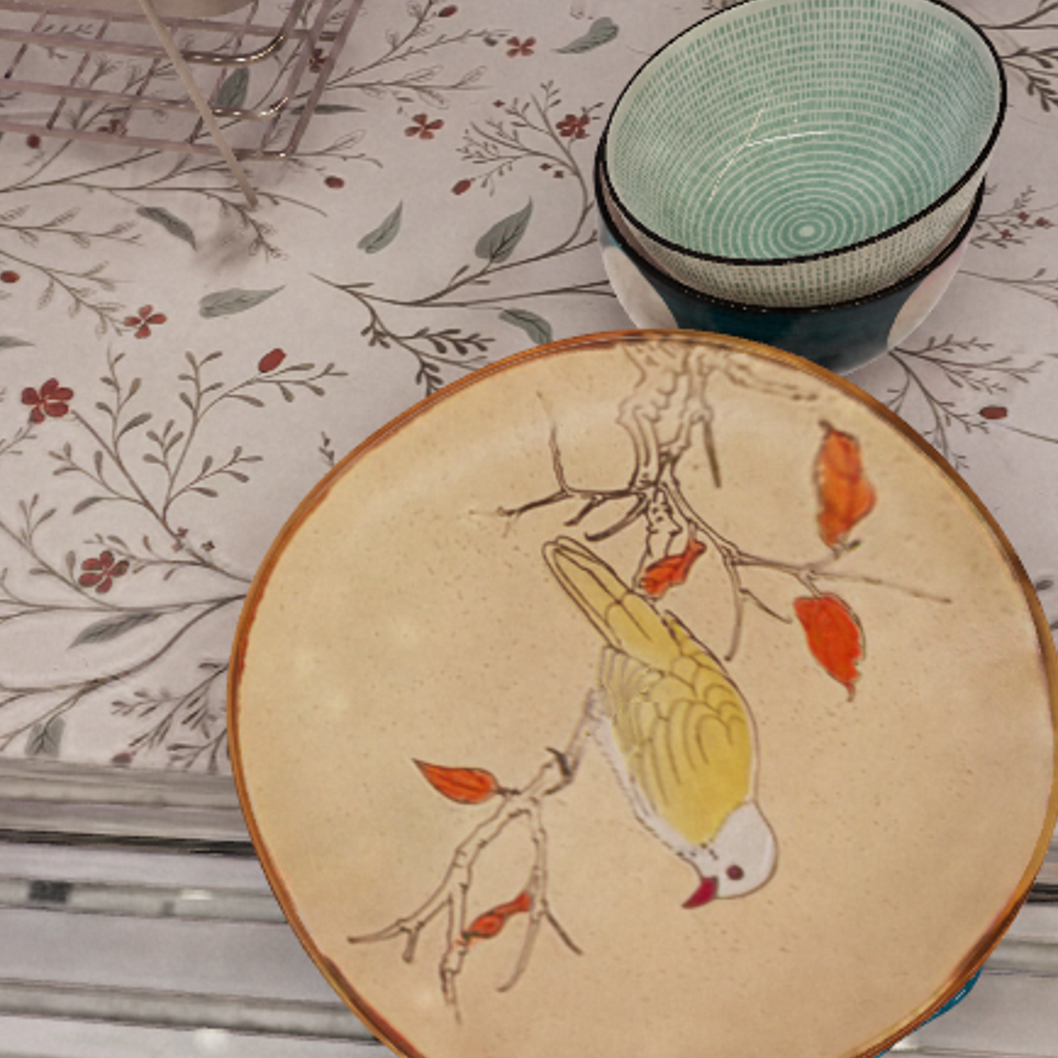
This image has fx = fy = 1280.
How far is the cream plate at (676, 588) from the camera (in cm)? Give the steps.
True size ≈ 19.6 cm
Edge pixels: (280, 911), (1011, 546)
Size in pixels = √((1011 − 280)² + (911 − 546)²) = 817 px
Distance from the camera = focal length × true size / size in pixels = 1280 × 19.6 / 817 = 30.7 cm
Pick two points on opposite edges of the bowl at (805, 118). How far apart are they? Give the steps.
True size ≈ 11.2 cm
Edge pixels: (602, 143), (997, 143)
Size in pixels = 997 − 602 = 395 px
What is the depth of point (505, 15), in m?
0.522
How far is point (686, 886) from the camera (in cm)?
30.5
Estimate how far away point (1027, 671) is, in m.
0.300
